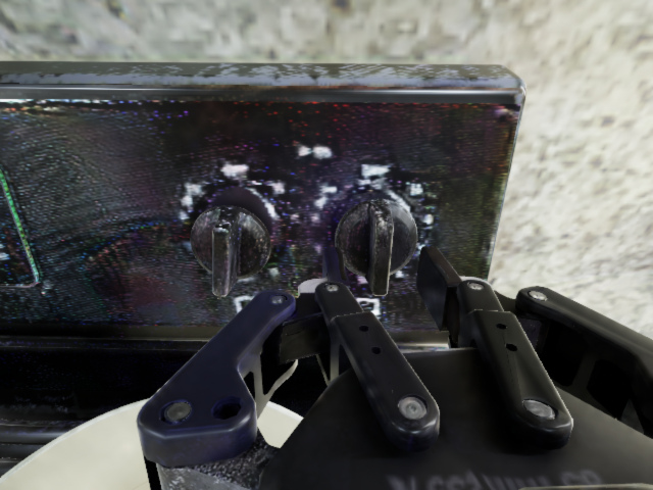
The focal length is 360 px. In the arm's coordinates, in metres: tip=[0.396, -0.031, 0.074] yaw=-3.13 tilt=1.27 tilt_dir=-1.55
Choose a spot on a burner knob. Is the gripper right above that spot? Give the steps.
Burner knob: at (372, 234)
Where the gripper would land: (374, 292)
Offset right in the picture ≈ -0.002 m
Offset up in the picture ≈ 0.011 m
Picture right, in the arm's axes = (cos(yaw), sin(yaw)) = (cos(-3.13), sin(-3.13)) = (-1.000, -0.012)
Picture up, in the arm's axes = (-sin(yaw), cos(yaw)) = (0.012, -1.000)
Move = offset right × picture right + offset up × picture up = -0.002 × (-1.000, -0.012) + 0.011 × (0.012, -1.000) = (0.002, -0.011) m
New position = tip + move = (0.396, -0.031) + (0.002, -0.011) = (0.398, -0.042) m
Length of the move = √(0.002² + (-0.011)²) = 0.011 m
Lined up (within 0.02 m)? 0.011 < 0.02, so yes
